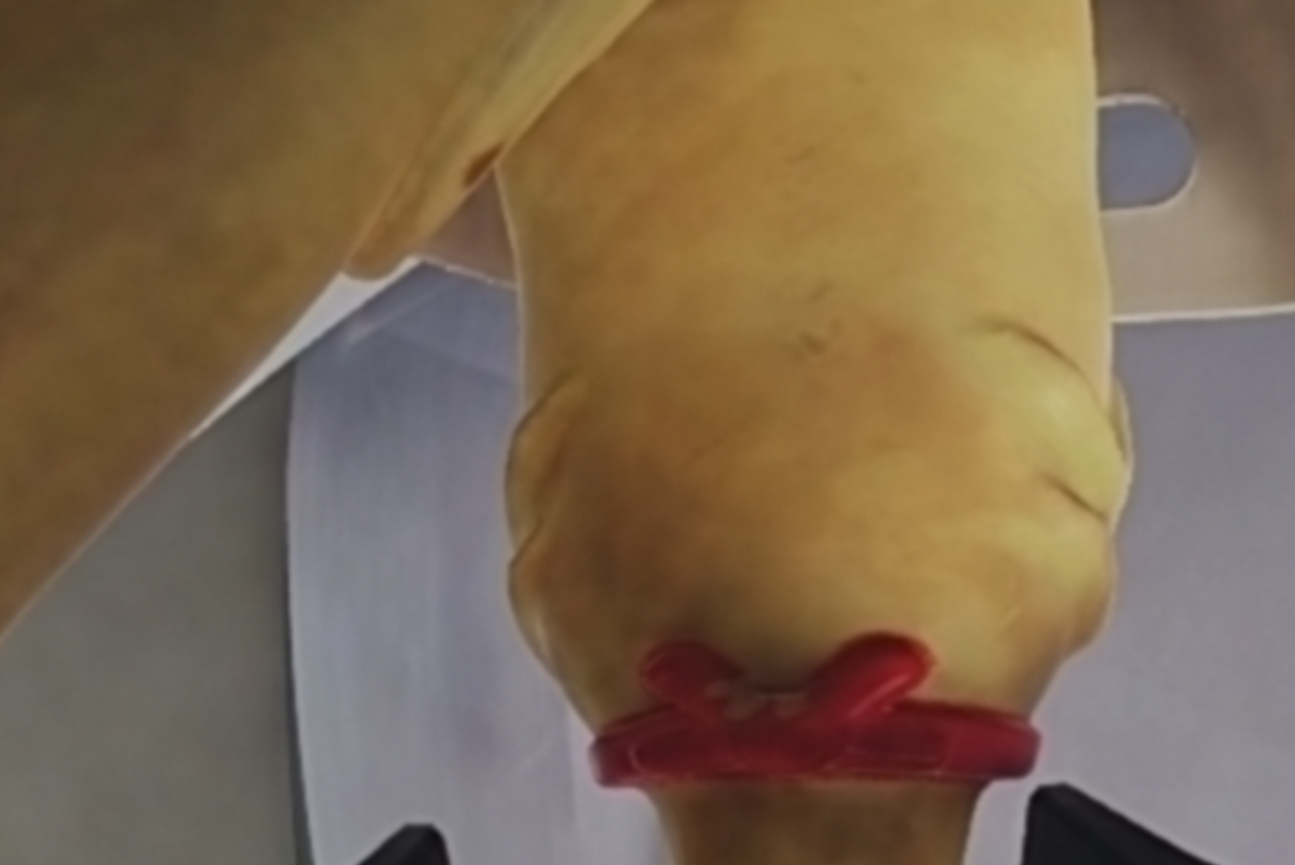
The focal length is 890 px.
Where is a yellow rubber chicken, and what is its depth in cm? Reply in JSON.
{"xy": [885, 175], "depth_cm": 8.6}
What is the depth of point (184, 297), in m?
0.050
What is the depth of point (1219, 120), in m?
0.157
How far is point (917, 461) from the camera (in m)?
0.080
